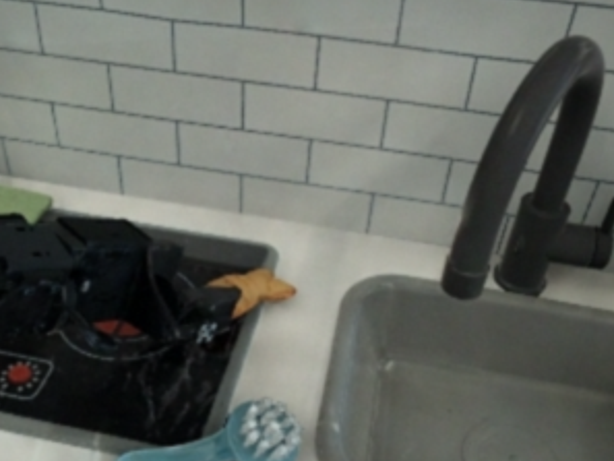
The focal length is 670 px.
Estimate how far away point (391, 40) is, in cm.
42.4
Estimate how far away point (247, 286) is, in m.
0.425
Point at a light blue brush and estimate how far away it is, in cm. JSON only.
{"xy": [251, 426], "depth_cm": 33.3}
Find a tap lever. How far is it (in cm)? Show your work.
Location: (604, 249)
Endpoints: (595, 268), (613, 198)
Apparent size = √((613 - 595)² + (268 - 198)²) = 72 px
Physical size ≈ 4.7 cm
Depth = focal length · physical size / apparent size = 670 · 4.7 / 72 = 43.7 cm
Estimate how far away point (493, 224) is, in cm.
32.3
